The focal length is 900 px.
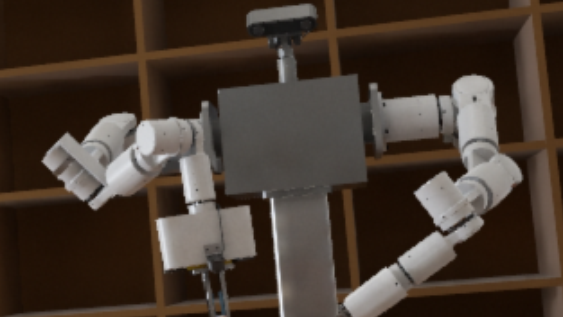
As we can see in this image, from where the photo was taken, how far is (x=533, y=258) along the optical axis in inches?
118.36

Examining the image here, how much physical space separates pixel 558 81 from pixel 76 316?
5.717 ft

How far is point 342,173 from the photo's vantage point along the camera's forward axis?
192.5cm

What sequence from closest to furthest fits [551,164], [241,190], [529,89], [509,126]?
[241,190]
[551,164]
[529,89]
[509,126]

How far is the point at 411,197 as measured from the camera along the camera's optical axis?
10.051 feet

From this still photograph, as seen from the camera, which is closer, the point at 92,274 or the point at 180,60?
the point at 180,60

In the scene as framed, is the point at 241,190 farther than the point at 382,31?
No

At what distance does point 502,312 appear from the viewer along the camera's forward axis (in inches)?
118.06

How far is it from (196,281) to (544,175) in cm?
119.1

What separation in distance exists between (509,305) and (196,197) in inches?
69.27

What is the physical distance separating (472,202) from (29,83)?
1933mm

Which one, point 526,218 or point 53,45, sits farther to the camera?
point 53,45

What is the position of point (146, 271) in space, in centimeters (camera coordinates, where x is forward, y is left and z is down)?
(312.7, 47.2, 39.3)

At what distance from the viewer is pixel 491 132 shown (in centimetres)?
179.9

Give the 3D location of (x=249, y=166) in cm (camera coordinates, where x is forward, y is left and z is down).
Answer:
(194.1, 7.0, 1.7)

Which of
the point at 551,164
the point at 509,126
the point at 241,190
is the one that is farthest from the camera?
the point at 509,126

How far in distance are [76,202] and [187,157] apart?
173.1 centimetres

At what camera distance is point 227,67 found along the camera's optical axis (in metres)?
3.067

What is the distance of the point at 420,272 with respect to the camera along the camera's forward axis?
4.699 feet

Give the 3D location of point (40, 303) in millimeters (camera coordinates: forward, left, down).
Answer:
(3153, 857, 515)

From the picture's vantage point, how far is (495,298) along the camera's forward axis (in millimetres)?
3005

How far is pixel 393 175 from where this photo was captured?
307.6cm

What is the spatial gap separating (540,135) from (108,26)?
1524 millimetres
